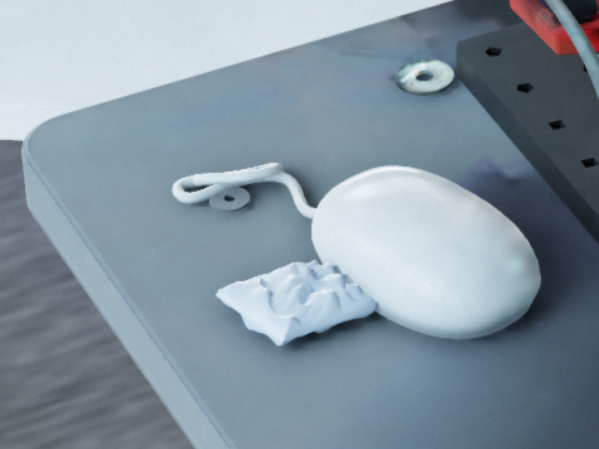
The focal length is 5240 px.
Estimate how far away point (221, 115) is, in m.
1.84
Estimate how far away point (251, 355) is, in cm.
172.4
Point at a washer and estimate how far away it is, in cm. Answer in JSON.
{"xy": [436, 69], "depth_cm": 184.9}
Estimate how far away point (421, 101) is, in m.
1.84
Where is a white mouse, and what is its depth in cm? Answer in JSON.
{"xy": [447, 289], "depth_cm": 171.3}
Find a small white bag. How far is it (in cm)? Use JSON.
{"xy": [284, 290], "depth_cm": 173.2}
